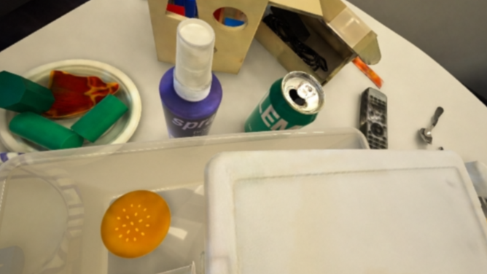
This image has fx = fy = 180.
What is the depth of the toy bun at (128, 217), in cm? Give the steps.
Physical span ~ 7.2 cm
Edges: (113, 201), (157, 246)
Apparent span = sqrt((157 - 113)**2 + (246 - 201)**2) = 63 px
Distance = focal length * physical span / apparent span = 180 * 7.2 / 63 = 20.6 cm
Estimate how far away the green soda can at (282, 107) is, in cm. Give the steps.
Physical span ~ 6.0 cm
Edges: (265, 94), (306, 125)
Apparent span = sqrt((306 - 265)**2 + (125 - 94)**2) = 51 px
Distance = focal length * physical span / apparent span = 180 * 6.0 / 51 = 21.2 cm
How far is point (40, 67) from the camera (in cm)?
23.9
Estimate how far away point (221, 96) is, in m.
0.153
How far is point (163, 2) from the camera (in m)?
0.216
